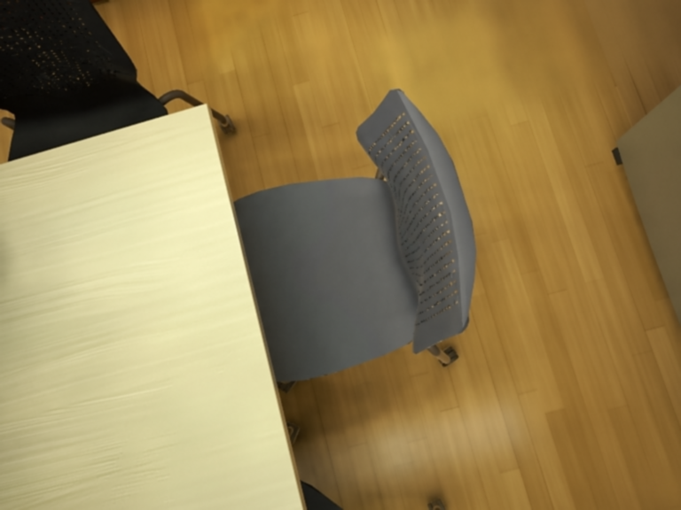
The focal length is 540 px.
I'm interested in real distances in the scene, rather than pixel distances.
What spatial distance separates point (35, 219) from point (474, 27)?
1444 mm

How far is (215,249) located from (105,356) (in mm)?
280

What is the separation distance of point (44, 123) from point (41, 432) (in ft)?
2.701

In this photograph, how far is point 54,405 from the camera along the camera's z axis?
99.2 centimetres

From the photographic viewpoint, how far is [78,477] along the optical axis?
96.6cm

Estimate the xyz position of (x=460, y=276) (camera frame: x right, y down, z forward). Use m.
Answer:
(0.186, 0.034, 0.841)

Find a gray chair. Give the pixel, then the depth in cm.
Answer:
[322,292], 128.3 cm

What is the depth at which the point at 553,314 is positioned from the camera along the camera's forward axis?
5.301 feet

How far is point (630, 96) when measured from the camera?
170.5cm

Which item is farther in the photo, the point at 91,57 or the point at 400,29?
the point at 400,29

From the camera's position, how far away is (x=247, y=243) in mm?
1282

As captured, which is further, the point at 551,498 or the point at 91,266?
the point at 551,498

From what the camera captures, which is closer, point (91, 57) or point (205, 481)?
point (205, 481)

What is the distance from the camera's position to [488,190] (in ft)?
5.564

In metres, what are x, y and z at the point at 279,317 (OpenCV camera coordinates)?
(-0.141, 0.145, 1.256)

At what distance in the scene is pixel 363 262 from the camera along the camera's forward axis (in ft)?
4.273

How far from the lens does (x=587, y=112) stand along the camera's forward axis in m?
1.709

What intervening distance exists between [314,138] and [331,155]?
0.082 metres
